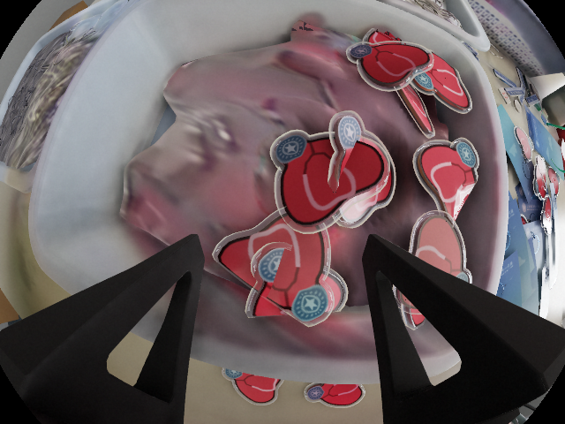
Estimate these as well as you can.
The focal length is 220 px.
- Is point (281,29) nearer to the camera than point (414,336), or the other way round?
(a) point (281,29)
(b) point (414,336)
- (b) point (414,336)
- Tell me the distance between point (525,252) and point (482,257).
(a) 17.5 centimetres
(b) 26.6 centimetres
- (a) 17.5 centimetres
- I want to know how far the loose red heart at (300,270) is from point (77,282).
(a) 8.6 centimetres
(b) 12.5 centimetres
(c) 26.3 centimetres
(d) 18.2 centimetres
- (b) 12.5 centimetres
